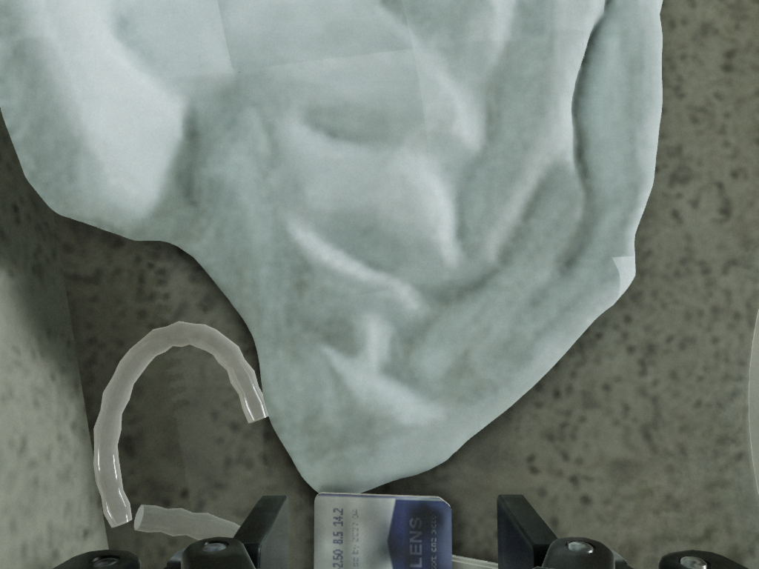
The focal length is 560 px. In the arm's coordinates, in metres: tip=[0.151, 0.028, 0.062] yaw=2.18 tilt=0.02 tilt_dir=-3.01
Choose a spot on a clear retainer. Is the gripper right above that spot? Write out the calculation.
Clear retainer: pixel (210, 523)
Going straight down, the gripper lands at: (387, 483)
Error right in the picture ~ -0.060 m
Error up in the picture ~ -0.011 m
Picture right, in the arm's axes = (cos(yaw), sin(yaw)) = (cos(2.18), sin(2.18)) = (-0.572, 0.820)
Picture up, in the arm's axes = (-sin(yaw), cos(yaw)) = (-0.820, -0.572)
Move = error right * picture right + error up * picture up = -0.060 * (-0.572, 0.820) + (-0.011) * (-0.820, -0.572) = (0.043, -0.043) m
Goal = tip + move = (0.151, 0.028) + (0.043, -0.043) = (0.194, -0.015) m
Distance to move = sqrt(0.043**2 + (-0.043)**2) = 0.061 m
Lined up (within 0.02 m)? 0.061 >= 0.02, so no
